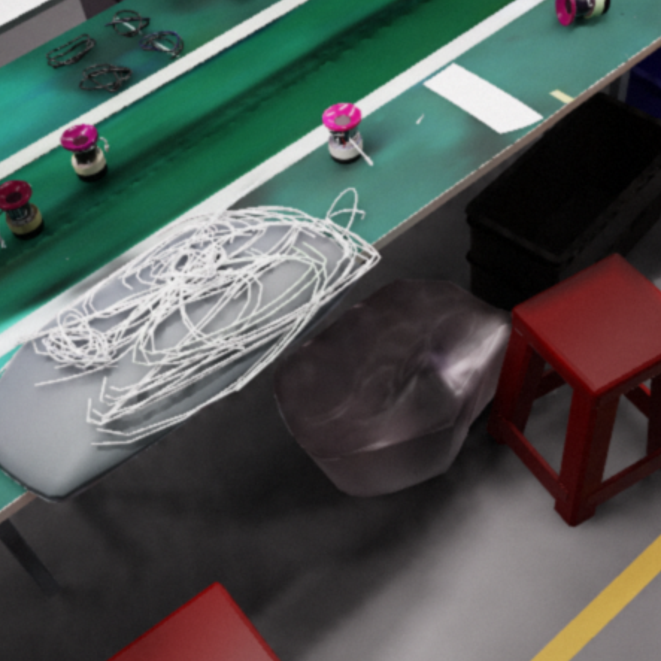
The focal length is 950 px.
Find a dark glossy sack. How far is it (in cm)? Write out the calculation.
Location: (421, 354)
Edge pixels: (310, 458), (500, 308)
Size in the image = √((500 - 310)² + (458 - 308)²) = 242 px
Actual size ≈ 58.3 cm
Distance = focal length · actual size / size in the image = 950 · 58.3 / 242 = 228.9 cm
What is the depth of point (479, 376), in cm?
213.3
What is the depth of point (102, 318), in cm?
161.3
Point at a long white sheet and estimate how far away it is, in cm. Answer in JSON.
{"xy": [482, 106], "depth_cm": 195.2}
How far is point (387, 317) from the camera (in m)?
2.215
